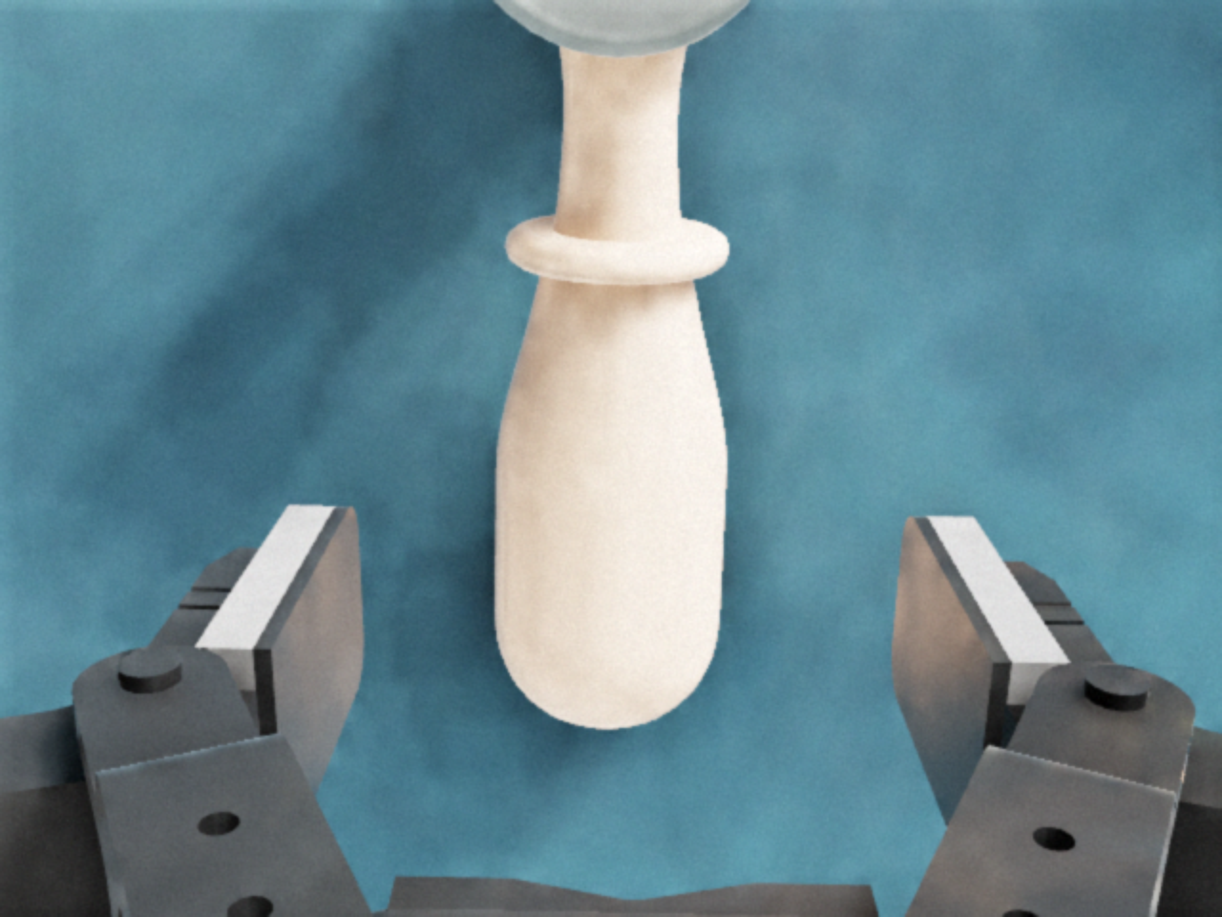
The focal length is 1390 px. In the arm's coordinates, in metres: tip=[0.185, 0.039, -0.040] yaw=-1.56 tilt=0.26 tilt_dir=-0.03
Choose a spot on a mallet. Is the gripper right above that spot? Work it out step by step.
Mallet: pixel (619, 658)
Where the gripper would land: (627, 579)
Error right in the picture ≈ -0.001 m
Error up in the picture ≈ -0.010 m
Picture right, in the arm's axes = (cos(yaw), sin(yaw)) = (cos(-1.56), sin(-1.56)) = (0.011, -1.000)
Picture up, in the arm's axes = (-sin(yaw), cos(yaw)) = (1.000, 0.011)
Move = error right × picture right + error up × picture up = -0.001 × (0.011, -1.000) + (-0.010) × (1.000, 0.011) = (-0.010, 0.001) m
New position = tip + move = (0.185, 0.039) + (-0.010, 0.001) = (0.175, 0.040) m
Length of the move = √((-0.010)² + 0.001²) = 0.010 m
Lined up (within 0.02 m)? 0.010 < 0.02, so yes
